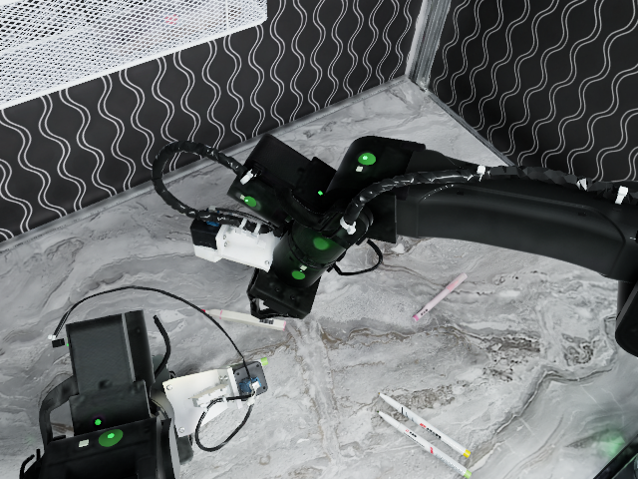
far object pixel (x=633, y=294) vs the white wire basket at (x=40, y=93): the white wire basket at (x=40, y=93)
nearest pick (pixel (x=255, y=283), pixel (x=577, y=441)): pixel (x=255, y=283)
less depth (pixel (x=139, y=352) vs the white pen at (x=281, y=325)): pixel (x=139, y=352)
